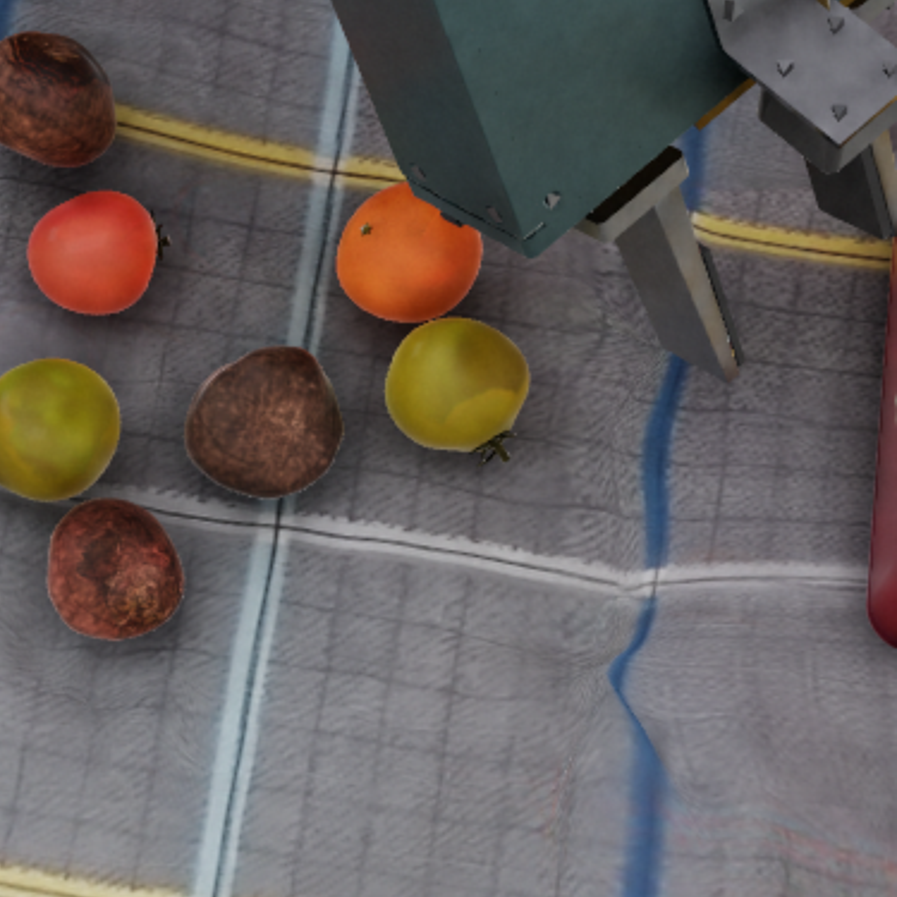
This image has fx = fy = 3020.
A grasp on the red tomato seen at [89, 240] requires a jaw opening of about 3.4 cm.
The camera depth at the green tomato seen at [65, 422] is 77.4 cm.
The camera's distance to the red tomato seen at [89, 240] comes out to 80.2 cm.
